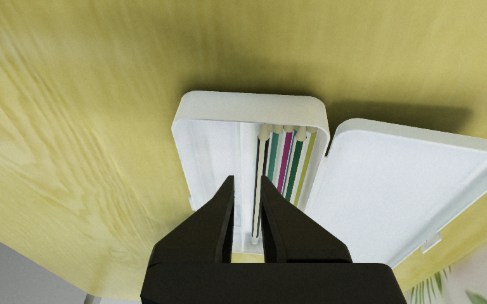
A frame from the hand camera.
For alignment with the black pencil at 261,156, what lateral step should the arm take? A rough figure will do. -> right by 1 centimetre
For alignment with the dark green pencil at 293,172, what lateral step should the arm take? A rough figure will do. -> right by 3 centimetres
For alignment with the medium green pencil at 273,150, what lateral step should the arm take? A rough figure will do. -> right by 2 centimetres
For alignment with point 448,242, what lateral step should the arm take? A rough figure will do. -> right by 21 centimetres
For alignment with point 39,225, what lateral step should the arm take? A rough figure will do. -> left by 25 centimetres
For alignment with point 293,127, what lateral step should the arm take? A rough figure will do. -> right by 3 centimetres
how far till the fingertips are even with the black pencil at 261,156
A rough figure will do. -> approx. 4 centimetres
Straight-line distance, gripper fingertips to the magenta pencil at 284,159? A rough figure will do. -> approx. 5 centimetres
